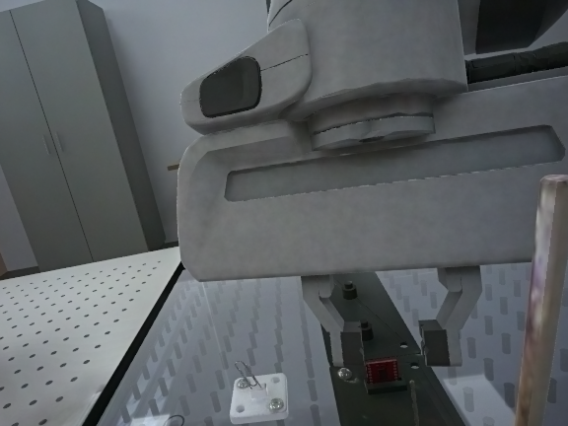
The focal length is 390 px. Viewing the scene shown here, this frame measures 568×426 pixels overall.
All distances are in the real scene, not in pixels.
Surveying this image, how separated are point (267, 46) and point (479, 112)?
93mm

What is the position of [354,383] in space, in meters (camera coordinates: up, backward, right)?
(-0.120, -0.278, 0.049)

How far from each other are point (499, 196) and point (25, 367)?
0.438 meters

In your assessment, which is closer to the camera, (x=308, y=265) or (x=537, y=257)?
(x=537, y=257)

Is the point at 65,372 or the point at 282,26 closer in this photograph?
the point at 282,26

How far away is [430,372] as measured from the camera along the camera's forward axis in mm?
278

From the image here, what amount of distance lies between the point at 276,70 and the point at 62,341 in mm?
399

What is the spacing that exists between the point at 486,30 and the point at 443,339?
0.184 m

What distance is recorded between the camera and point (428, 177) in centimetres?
17.6

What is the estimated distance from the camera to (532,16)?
0.233 metres

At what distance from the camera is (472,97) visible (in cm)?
17.0

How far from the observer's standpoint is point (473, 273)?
0.177m

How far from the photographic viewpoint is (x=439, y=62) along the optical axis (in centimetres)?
15.6

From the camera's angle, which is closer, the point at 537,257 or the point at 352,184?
the point at 537,257

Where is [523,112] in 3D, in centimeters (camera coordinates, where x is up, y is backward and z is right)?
(4.0, -16.6, 9.6)

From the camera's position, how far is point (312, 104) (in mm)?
164

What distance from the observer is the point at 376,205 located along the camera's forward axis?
177 millimetres
